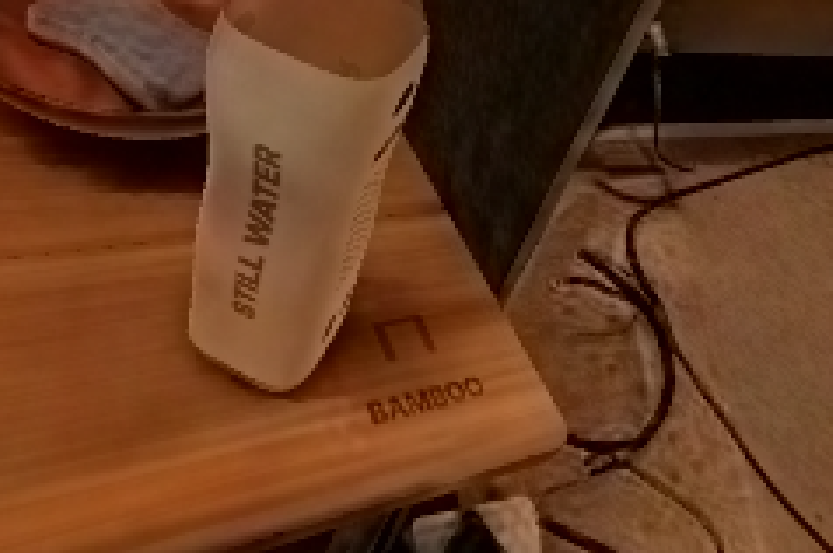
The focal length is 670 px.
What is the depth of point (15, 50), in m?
0.379
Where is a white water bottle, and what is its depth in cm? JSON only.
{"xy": [299, 110], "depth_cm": 18.4}
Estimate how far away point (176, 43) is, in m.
0.390
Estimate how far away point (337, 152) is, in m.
0.190
